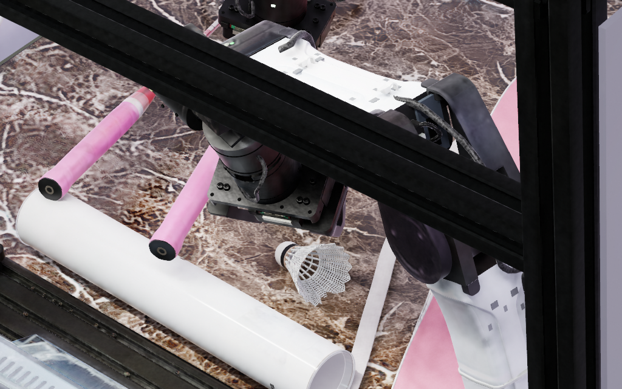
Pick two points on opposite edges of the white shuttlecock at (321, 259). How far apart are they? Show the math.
Real size: about 5.7 cm
Opposite edges: (293, 280), (342, 246)
Apparent size = sqrt((342 - 293)^2 + (280 - 246)^2) = 60 px
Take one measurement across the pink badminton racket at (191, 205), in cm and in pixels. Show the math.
Real size: about 2.6 cm
Opposite edges: (177, 197), (200, 211)
Apparent size = sqrt((200 - 177)^2 + (211 - 197)^2) = 27 px
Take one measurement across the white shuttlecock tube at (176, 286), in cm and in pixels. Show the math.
Real size: about 6.4 cm
Opposite edges: (157, 321), (190, 262)
Apparent size = sqrt((190 - 157)^2 + (321 - 262)^2) = 68 px
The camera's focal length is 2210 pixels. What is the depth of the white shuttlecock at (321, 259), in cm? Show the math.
Distance from the camera = focal length * real size / apparent size = 2210 * 5.7 / 60 = 209.9 cm
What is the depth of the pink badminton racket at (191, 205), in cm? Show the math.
Distance from the camera = focal length * real size / apparent size = 2210 * 2.6 / 27 = 212.8 cm
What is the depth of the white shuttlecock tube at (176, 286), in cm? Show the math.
Distance from the camera = focal length * real size / apparent size = 2210 * 6.4 / 68 = 208.0 cm
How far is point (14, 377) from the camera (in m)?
2.083
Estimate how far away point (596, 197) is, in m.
1.084
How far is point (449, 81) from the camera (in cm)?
160.5
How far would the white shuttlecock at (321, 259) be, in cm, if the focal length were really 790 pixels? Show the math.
Distance from the camera = focal length * real size / apparent size = 790 * 5.7 / 60 = 75.0 cm
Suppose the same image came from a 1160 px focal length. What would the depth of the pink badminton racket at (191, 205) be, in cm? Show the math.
Distance from the camera = focal length * real size / apparent size = 1160 * 2.6 / 27 = 111.7 cm
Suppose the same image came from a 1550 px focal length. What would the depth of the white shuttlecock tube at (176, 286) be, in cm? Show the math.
Distance from the camera = focal length * real size / apparent size = 1550 * 6.4 / 68 = 145.9 cm
